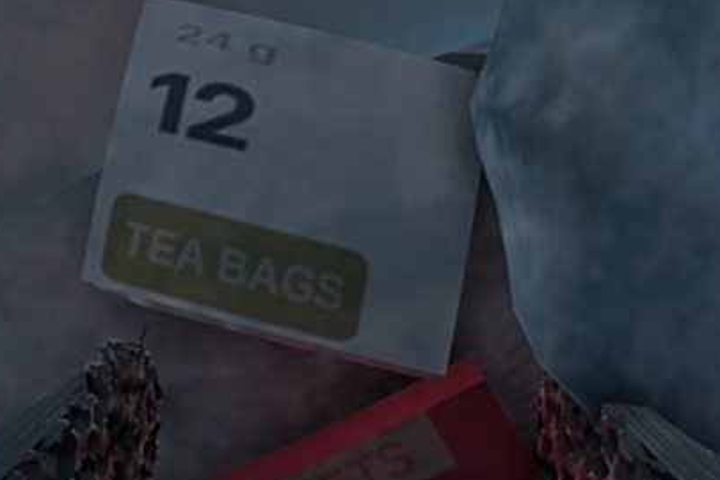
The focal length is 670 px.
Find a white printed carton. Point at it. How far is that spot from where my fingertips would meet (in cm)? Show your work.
Where the fingertips would meet: pixel (345, 382), depth ≈ 10.1 cm
White printed carton: pixel (340, 242), depth ≈ 9.2 cm
Ahead = object depth - fingertip depth = 9.2 - 10.1 = -0.9 cm
Right of the fingertips ≈ 0.0 cm
Down from the fingertips ≈ -2.1 cm
Straight-line distance = √(ahead² + right² + down²) = √((-0.9)² + 0.0² + (-2.1)²) = 2.3 cm
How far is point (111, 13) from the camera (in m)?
0.111
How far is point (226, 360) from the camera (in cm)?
12.4
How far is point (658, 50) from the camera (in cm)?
7.7
